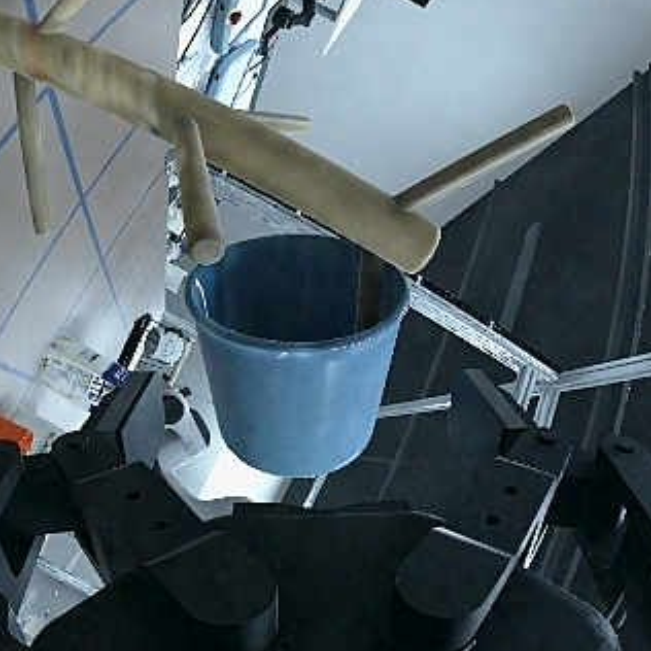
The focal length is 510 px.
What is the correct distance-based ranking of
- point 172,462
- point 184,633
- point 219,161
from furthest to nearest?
1. point 172,462
2. point 219,161
3. point 184,633

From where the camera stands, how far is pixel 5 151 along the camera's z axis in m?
0.359

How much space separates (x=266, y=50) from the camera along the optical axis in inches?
55.90

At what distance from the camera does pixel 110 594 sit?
60 millimetres

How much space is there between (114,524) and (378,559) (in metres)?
0.040

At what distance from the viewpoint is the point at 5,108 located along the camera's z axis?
1.064 ft

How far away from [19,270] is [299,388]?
504 mm

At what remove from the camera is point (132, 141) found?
0.659 meters

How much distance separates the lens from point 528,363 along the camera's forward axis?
1.003m

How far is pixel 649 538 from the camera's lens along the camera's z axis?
0.073m

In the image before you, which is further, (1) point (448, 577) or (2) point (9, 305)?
(2) point (9, 305)

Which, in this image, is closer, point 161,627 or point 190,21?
point 161,627

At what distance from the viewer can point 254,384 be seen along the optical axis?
0.504 feet

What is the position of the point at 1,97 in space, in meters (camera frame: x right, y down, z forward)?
(-0.248, -0.181, 0.311)

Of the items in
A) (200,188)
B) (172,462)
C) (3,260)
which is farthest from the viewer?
(172,462)

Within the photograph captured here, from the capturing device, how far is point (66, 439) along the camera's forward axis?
0.306 ft

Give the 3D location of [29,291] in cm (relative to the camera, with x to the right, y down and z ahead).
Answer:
(-37.5, -4.6, 56.9)

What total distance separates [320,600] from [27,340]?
718mm

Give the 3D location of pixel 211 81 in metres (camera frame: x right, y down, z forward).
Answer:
(-0.260, -0.579, 1.083)

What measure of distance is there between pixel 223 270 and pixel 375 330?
7.1cm

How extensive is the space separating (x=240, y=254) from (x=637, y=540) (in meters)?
0.164

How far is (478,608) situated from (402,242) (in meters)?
0.121

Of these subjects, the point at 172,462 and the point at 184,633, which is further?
the point at 172,462
